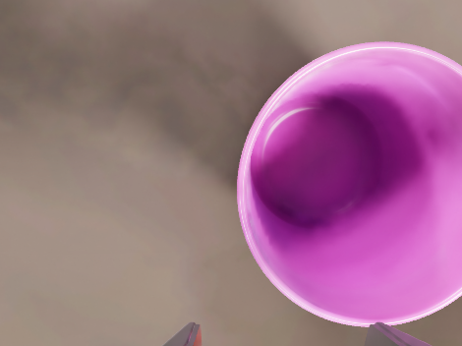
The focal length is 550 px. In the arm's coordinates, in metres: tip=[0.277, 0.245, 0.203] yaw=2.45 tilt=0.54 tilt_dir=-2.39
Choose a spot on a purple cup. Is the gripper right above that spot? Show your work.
Purple cup: pixel (353, 234)
Spot straight below the gripper: (240, 229)
Gap right in the picture ≈ 0.041 m
Gap up in the picture ≈ 0.003 m
Picture right, in the arm's axes = (cos(yaw), sin(yaw)) = (cos(2.45), sin(2.45)) = (-0.770, 0.638)
Picture up, in the arm's axes = (-sin(yaw), cos(yaw)) = (-0.638, -0.770)
Move = gap right × picture right + gap up × picture up = 0.041 × (-0.770, 0.638) + 0.003 × (-0.638, -0.770) = (-0.033, 0.024) m
Goal = tip + move = (0.277, 0.245) + (-0.033, 0.024) = (0.244, 0.269) m
Length of the move = √((-0.033)² + 0.024²) = 0.041 m
Lined up (within 0.02 m)? 0.041 ≥ 0.02, so no
